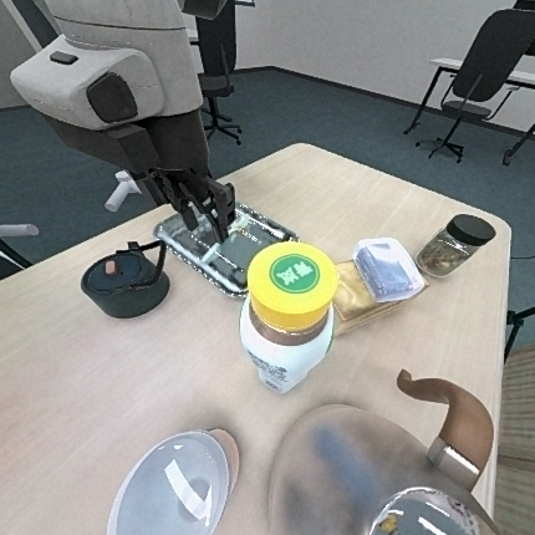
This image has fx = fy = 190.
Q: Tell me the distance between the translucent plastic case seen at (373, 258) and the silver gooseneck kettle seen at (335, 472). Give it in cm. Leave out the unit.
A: 21.7
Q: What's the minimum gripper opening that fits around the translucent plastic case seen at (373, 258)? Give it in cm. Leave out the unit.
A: 6.7
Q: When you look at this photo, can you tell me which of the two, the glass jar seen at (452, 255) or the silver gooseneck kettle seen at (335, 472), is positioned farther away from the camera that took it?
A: glass jar
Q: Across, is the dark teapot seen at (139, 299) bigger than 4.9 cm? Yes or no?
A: Yes.
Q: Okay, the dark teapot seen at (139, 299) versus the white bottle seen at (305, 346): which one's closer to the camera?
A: white bottle
